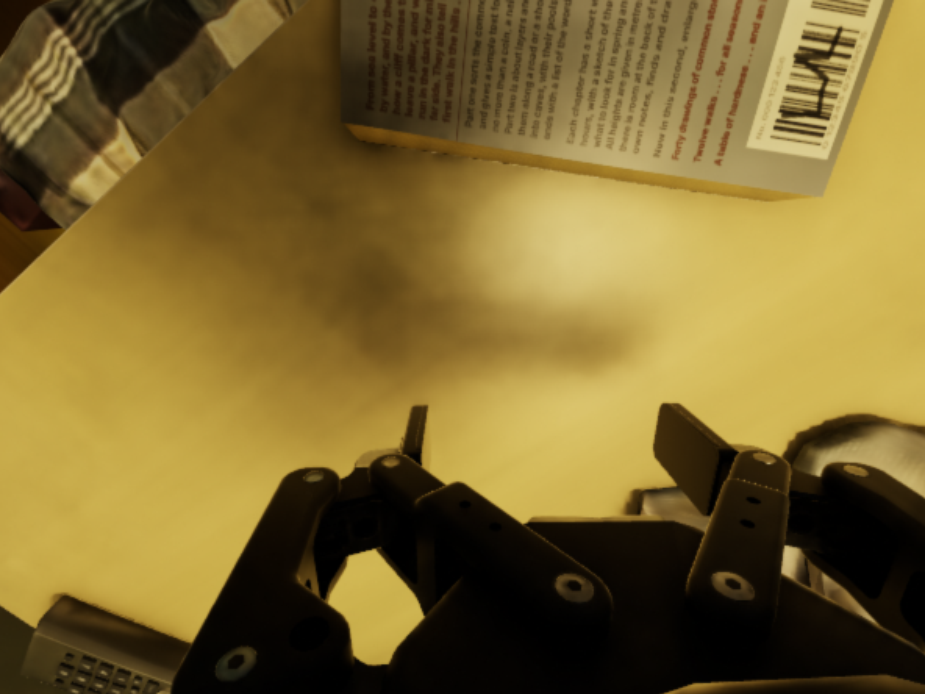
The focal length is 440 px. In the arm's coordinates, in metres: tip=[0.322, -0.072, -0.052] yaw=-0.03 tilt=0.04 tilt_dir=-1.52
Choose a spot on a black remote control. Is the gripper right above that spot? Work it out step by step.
Black remote control: at (82, 663)
Where the gripper would land: (521, 370)
Error right in the picture ≈ -0.246 m
Error up in the picture ≈ -0.168 m
Picture right, in the arm's axes = (cos(yaw), sin(yaw)) = (cos(-0.03), sin(-0.03)) = (1.000, -0.030)
Picture up, in the arm's axes = (-sin(yaw), cos(yaw)) = (0.030, 1.000)
Move = error right · picture right + error up · picture up = -0.246 · (1.000, -0.030) + (-0.168) · (0.030, 1.000) = (-0.251, -0.161) m
New position = tip + move = (0.322, -0.072) + (-0.251, -0.161) = (0.071, -0.233) m
Length of the move = √((-0.251)² + (-0.161)²) = 0.298 m
Lined up (within 0.02 m)? 0.298 ≥ 0.02, so no
